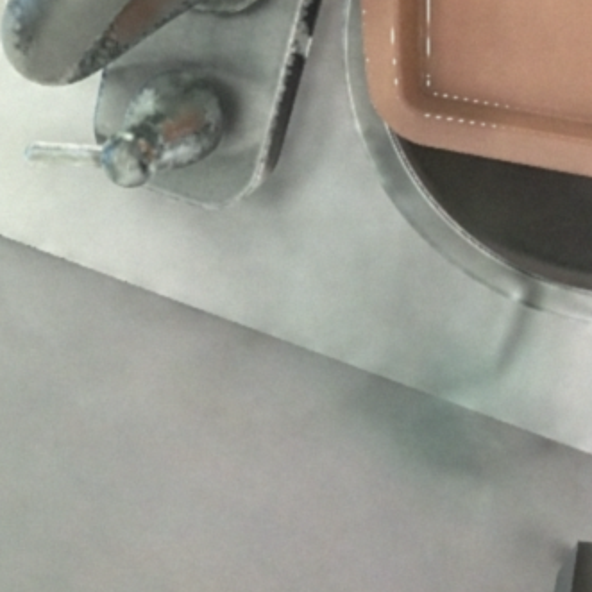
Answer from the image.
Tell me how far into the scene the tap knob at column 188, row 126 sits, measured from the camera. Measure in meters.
The tap knob at column 188, row 126 sits about 0.371 m away.
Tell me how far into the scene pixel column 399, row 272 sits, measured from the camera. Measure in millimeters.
417 mm, roughly.
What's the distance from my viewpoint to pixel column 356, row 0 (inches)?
Roughly 15.1 in from the viewpoint.
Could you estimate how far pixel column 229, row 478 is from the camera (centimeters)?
Roughly 36.7 cm.
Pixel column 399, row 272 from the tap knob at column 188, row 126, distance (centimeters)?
Somewhere around 8.7 cm.
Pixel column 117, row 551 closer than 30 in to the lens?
Yes
